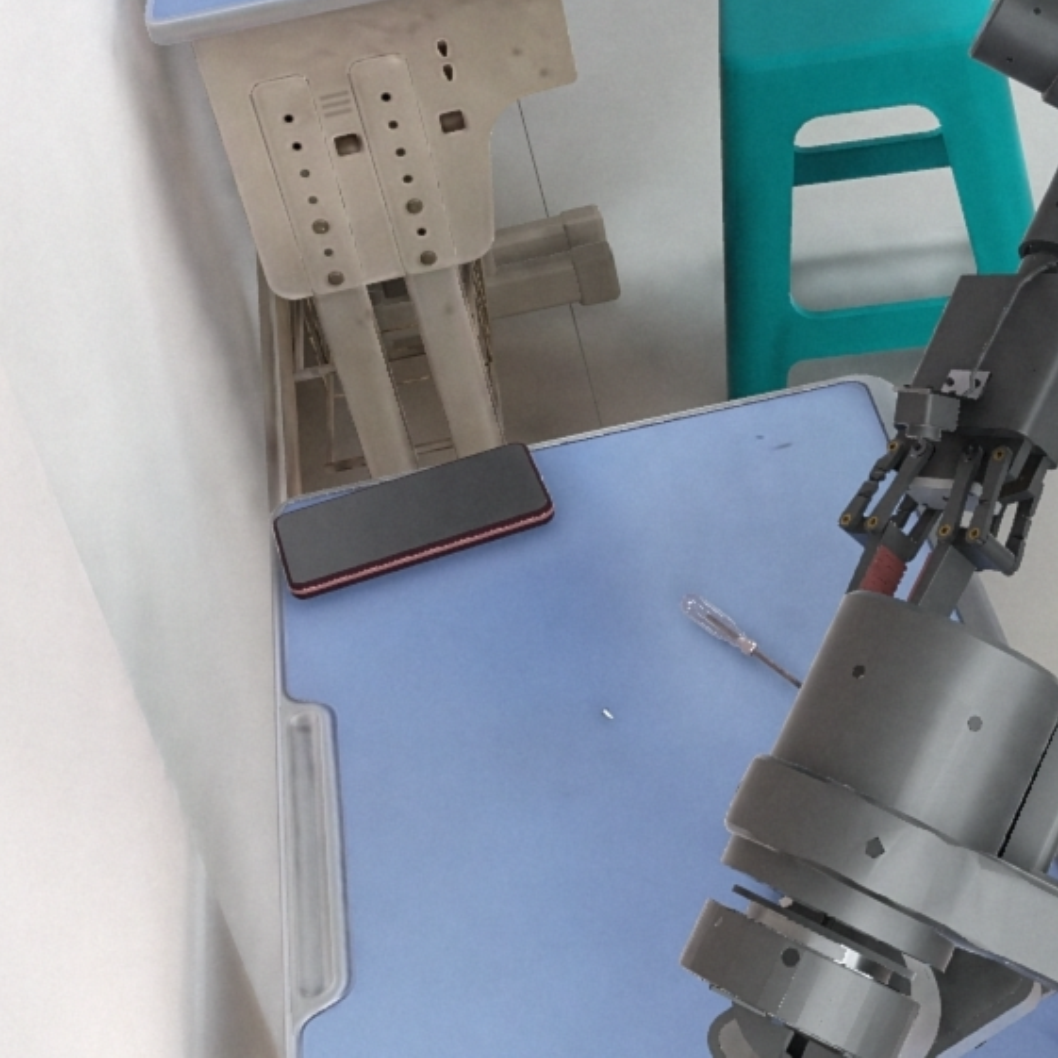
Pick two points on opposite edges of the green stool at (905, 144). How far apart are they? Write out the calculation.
True size ≈ 30.9 cm
Opposite edges: (722, 172), (1018, 128)
Size in the image = √((1018 - 722)² + (172 - 128)²) = 299 px
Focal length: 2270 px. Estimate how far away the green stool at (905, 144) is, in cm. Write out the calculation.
Depth = focal length × true size / size in the image = 2270 × 30.9 / 299 = 234.6 cm
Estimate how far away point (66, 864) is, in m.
0.99
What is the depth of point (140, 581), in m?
1.62
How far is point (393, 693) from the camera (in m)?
1.26
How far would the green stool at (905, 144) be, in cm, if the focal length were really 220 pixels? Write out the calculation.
Depth = focal length × true size / size in the image = 220 × 30.9 / 299 = 22.7 cm
